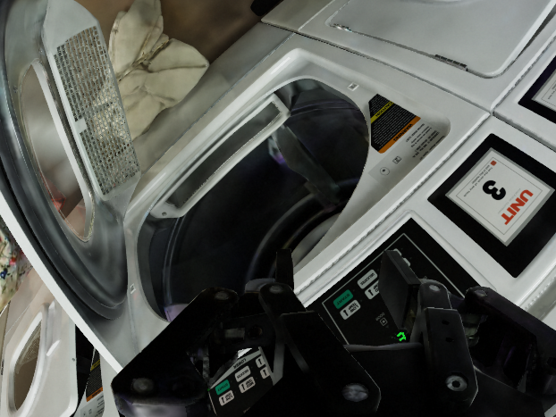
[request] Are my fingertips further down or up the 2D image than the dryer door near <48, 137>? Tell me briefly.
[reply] In the 2D image, the fingertips appear further down.
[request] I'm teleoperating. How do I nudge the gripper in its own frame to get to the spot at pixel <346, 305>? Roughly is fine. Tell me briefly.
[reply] Move 5cm right, 13cm down and 17cm forward.
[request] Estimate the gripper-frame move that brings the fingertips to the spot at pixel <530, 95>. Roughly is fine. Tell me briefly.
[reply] 29cm right, 11cm up and 22cm forward in the gripper frame.
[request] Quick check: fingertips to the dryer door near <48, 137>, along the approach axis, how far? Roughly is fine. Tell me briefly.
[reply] 28cm ahead.
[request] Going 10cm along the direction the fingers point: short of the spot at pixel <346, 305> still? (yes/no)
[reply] yes
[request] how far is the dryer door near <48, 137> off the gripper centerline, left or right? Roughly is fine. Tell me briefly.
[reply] 35cm left.
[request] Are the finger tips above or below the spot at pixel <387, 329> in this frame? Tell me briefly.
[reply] In the frame, the finger tips are above the spot at pixel <387, 329>.
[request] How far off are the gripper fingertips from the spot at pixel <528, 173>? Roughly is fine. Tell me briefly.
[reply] 29cm in a straight line.
